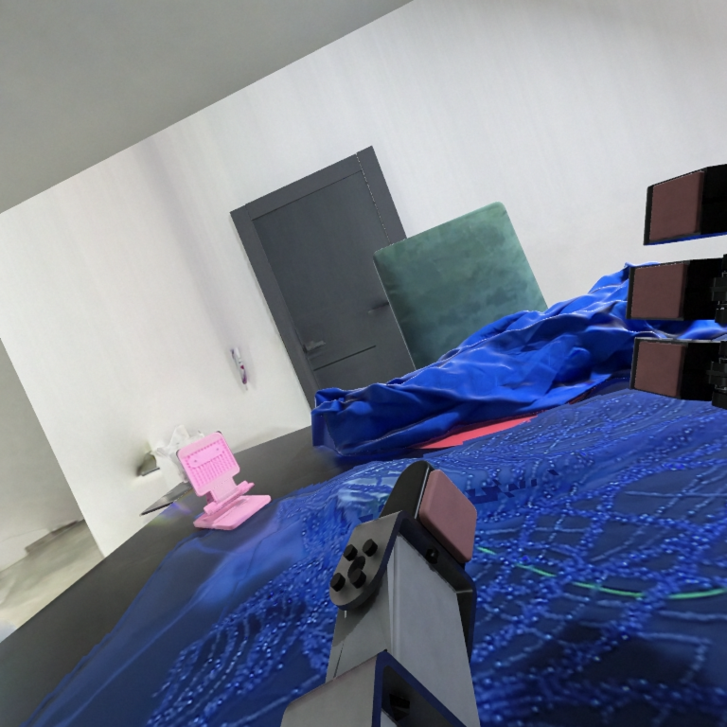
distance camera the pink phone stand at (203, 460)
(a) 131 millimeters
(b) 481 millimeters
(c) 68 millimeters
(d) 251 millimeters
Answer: (b) 481 millimeters
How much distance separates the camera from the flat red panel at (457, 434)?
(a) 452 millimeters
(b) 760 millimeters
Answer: (a) 452 millimeters
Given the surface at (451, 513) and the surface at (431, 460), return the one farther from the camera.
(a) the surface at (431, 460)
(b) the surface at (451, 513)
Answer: (a) the surface at (431, 460)
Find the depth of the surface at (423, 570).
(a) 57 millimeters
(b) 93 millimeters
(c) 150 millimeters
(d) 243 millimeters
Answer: (b) 93 millimeters
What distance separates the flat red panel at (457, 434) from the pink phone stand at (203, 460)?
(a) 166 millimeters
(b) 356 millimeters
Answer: (b) 356 millimeters
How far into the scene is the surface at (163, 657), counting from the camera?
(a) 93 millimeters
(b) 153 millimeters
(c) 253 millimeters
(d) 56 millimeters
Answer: (c) 253 millimeters
